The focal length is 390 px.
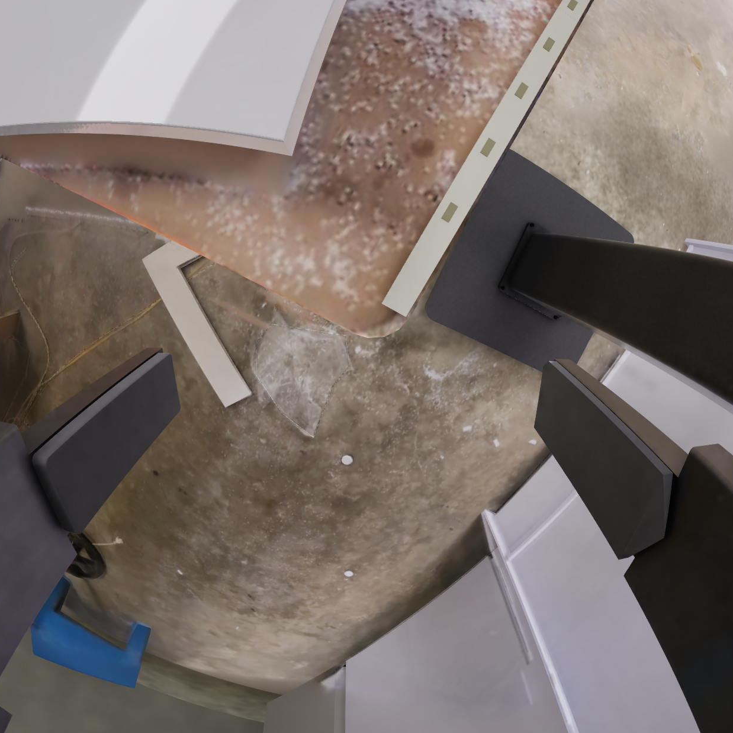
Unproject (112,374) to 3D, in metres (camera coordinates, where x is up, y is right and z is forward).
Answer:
(-0.002, -0.048, 0.063)

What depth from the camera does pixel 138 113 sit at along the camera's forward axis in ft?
0.25

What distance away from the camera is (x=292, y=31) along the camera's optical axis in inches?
2.91

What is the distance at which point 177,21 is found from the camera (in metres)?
0.07

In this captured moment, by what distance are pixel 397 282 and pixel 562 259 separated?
2.208 feet

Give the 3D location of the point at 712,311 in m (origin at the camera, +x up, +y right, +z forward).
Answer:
(0.064, 0.404, 0.320)

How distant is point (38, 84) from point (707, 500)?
186mm

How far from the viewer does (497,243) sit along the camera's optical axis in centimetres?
88.6

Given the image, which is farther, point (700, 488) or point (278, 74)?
point (278, 74)

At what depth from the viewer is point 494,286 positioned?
92.3cm

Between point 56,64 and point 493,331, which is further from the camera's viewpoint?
point 493,331

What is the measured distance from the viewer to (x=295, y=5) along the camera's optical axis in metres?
0.07

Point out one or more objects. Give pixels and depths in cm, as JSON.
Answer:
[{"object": "translucent offcut", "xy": [291, 376], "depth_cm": 102.6}, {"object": "off-white board strip", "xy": [202, 347], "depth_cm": 95.7}, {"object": "off-white trim strip", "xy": [527, 77], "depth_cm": 13.7}]

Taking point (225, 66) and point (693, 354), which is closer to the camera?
point (225, 66)

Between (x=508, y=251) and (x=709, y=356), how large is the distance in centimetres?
64.3

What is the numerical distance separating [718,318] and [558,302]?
1.198 ft

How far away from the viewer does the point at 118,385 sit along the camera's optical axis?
0.196 ft

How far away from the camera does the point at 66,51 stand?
6.6 cm
